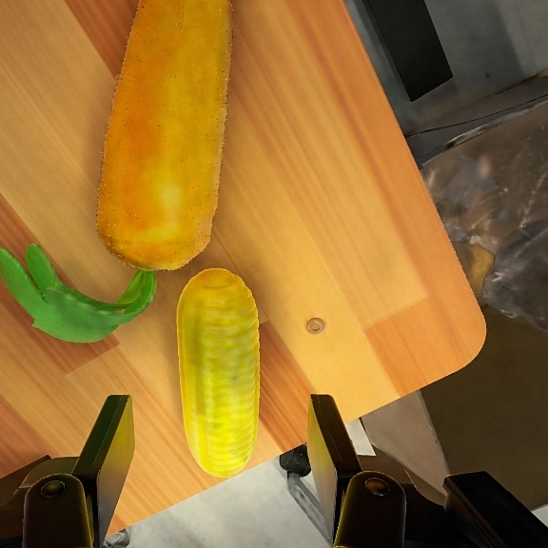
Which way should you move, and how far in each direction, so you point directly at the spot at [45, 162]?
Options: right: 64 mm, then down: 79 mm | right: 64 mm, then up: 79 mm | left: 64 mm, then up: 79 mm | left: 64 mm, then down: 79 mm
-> left: 64 mm, then up: 79 mm
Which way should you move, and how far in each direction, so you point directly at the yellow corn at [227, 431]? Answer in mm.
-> Right: 2 mm, then down: 17 mm
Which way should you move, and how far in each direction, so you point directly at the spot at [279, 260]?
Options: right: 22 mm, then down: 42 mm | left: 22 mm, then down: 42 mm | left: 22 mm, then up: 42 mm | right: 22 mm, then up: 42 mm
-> right: 22 mm, then up: 42 mm
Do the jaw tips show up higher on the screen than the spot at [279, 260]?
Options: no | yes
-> no
